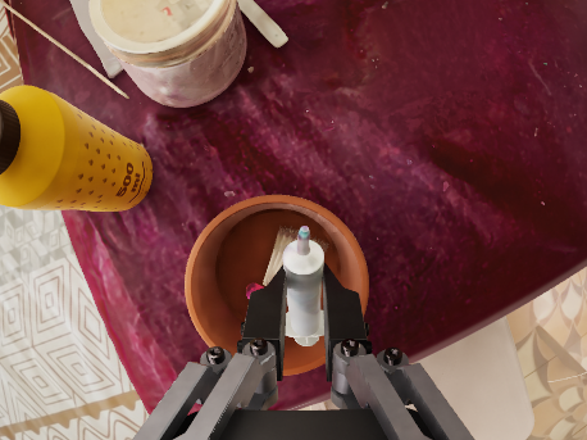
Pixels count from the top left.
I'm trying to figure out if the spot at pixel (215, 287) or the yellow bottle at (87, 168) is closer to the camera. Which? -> The yellow bottle at (87, 168).
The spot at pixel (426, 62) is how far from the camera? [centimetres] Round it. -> Approx. 36 cm.
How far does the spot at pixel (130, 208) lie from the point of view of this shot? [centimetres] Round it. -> Approx. 34 cm.
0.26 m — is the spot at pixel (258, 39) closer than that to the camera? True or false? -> False.
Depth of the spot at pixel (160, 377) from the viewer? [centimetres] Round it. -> Approx. 36 cm.
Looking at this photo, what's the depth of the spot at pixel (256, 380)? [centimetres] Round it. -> Approx. 12 cm.
